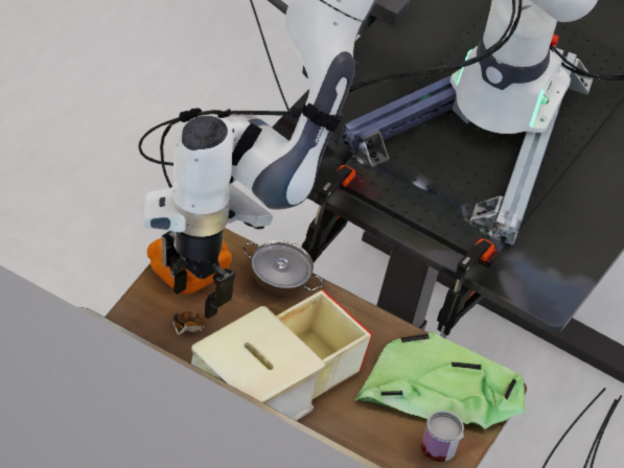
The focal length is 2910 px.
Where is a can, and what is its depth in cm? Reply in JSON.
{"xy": [442, 444], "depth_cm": 449.9}
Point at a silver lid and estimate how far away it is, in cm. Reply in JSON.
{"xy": [271, 260], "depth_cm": 470.5}
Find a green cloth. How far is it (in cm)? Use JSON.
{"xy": [418, 368], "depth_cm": 465.1}
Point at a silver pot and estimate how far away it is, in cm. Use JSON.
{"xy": [289, 243], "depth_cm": 474.5}
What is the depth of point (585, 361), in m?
5.702
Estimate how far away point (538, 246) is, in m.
4.801
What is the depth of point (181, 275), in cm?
458.4
